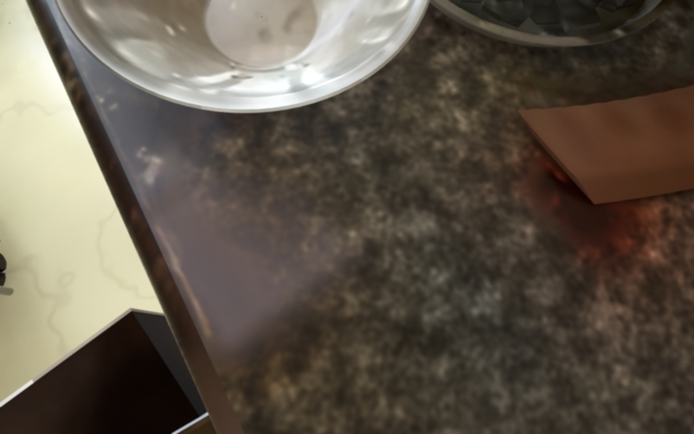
Measured from the camera, the reddish-brown strip at (629, 152) is 31.3cm away.
The distance from the camera to the surface at (366, 3) is 31.1cm.
The surface at (366, 3) and the surface at (358, 81) sit about 10.3cm from each other.
